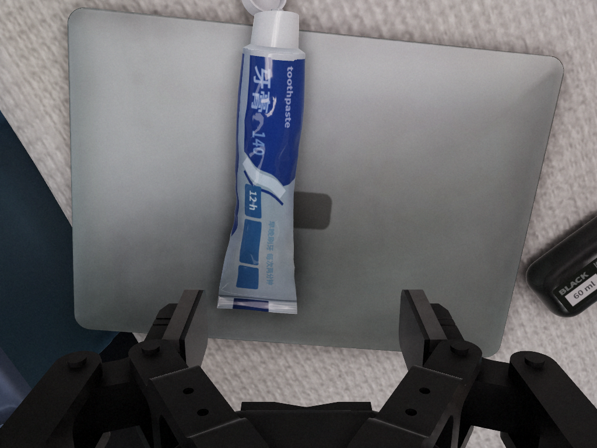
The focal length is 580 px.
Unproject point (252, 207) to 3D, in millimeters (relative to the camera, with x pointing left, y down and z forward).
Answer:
(27, -10, 346)

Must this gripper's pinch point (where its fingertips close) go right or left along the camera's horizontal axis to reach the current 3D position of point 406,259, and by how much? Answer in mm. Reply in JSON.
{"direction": "right", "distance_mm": 72}

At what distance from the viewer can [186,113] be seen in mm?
360

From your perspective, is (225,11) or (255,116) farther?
(225,11)

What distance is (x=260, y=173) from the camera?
1.108 feet

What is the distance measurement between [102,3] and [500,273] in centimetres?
31.3

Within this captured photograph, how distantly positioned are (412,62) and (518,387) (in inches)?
9.88

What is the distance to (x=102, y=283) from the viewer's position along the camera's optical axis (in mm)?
394

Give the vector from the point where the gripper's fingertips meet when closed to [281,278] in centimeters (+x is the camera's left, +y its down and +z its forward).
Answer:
(1.3, 0.4, 17.0)

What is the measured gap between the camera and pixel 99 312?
40.1 centimetres

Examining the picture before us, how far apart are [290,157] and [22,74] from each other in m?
0.180

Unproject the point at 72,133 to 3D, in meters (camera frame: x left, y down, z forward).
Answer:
(0.142, -0.057, 0.363)

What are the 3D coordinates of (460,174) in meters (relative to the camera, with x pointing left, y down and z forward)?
(-0.106, -0.032, 0.378)

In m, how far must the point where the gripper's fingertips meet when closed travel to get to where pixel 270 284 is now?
0.174

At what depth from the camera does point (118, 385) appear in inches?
5.97

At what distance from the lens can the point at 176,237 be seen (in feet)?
1.263

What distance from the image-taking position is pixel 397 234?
0.389 metres

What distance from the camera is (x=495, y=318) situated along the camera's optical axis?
0.412 metres

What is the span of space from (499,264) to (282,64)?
0.669 feet

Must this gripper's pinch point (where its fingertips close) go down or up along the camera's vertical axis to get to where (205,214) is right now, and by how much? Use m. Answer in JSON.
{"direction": "up", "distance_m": 0.038}

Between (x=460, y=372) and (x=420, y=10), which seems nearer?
(x=460, y=372)

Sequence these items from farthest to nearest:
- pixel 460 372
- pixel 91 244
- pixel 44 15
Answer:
pixel 91 244 > pixel 44 15 > pixel 460 372

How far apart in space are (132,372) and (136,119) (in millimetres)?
237

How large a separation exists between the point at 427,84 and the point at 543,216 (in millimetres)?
131

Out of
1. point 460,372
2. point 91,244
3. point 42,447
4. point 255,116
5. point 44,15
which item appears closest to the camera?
point 42,447

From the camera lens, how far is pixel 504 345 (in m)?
0.437

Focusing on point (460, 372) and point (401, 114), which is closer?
point (460, 372)
